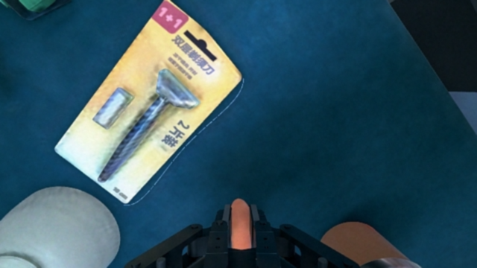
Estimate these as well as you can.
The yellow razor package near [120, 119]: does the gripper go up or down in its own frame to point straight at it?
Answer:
up
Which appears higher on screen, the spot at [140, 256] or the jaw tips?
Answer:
the jaw tips
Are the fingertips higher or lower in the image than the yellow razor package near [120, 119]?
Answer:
lower
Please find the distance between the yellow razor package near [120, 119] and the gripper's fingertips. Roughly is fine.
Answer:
roughly 15cm
